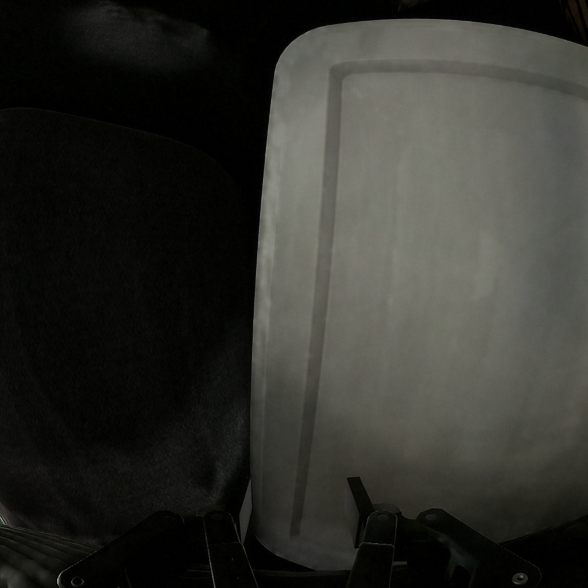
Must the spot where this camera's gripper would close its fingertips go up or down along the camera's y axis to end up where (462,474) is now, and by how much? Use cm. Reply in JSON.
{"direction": "down", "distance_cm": 5.0}

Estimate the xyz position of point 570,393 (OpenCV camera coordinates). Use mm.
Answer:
(215, 78, 153)

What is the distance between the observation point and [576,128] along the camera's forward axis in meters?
0.127

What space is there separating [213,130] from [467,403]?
0.356 meters

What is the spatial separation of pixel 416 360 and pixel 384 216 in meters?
0.108

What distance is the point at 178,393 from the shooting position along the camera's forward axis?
213 millimetres

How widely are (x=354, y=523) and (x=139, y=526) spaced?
8.8cm

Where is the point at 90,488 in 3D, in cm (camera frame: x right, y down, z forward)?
(-16.0, 15.3, 16.1)

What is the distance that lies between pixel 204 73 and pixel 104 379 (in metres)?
0.284

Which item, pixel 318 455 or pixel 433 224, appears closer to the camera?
pixel 433 224

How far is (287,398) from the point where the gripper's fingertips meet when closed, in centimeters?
10.0

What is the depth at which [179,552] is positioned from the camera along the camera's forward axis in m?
0.078

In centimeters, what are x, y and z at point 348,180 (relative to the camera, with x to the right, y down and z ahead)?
(4.0, -8.2, 20.4)

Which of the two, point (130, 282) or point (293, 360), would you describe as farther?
point (293, 360)

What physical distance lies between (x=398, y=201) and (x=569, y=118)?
0.162m

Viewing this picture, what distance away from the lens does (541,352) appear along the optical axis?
0.167m

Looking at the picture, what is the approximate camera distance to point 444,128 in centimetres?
17.6

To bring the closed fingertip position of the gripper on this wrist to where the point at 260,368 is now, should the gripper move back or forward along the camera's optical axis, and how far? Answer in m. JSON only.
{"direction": "forward", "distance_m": 0.106}

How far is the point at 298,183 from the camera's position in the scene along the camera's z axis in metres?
0.211

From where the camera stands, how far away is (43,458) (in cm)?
14.3

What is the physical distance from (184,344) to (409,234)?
18.6 centimetres

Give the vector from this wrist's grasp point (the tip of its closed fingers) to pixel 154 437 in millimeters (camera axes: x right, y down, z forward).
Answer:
(-110, 5, 60)

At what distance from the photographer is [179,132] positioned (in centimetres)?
26.8

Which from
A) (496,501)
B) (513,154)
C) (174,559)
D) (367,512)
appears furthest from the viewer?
(496,501)

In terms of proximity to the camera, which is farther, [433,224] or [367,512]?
[433,224]

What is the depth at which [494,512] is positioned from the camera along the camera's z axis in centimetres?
18.2

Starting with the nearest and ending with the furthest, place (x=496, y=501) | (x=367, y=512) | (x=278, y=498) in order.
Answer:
(x=367, y=512)
(x=496, y=501)
(x=278, y=498)
